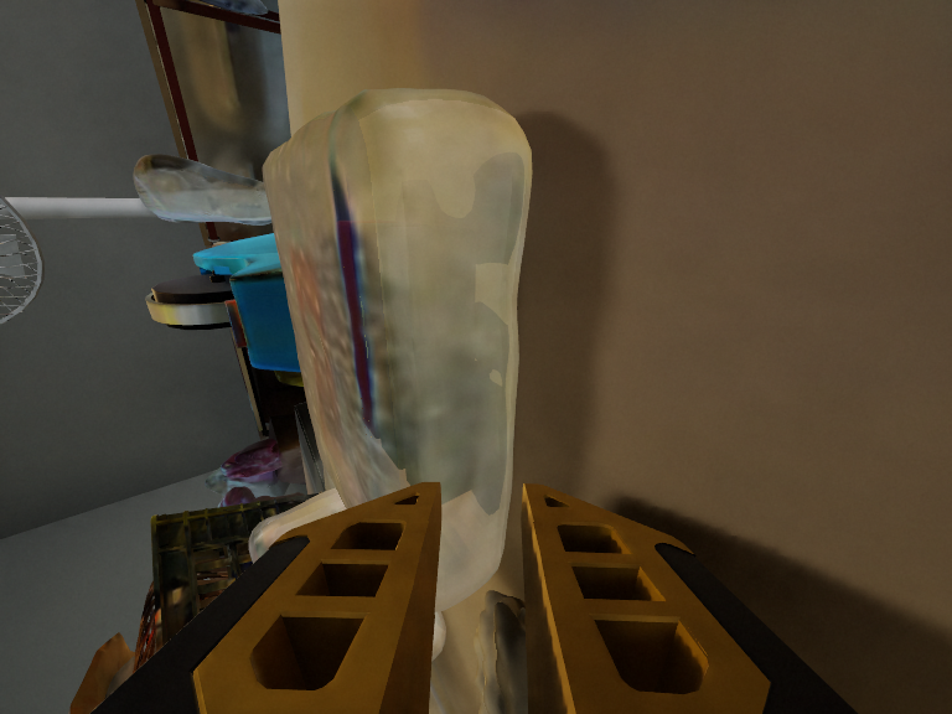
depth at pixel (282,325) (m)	0.21
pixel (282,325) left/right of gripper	left
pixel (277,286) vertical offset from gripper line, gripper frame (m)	up 0.02
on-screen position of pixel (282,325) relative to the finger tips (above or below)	above
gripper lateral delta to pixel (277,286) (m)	left 0.12
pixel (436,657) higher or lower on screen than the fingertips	lower
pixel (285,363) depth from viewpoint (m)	0.22
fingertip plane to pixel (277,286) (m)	0.12
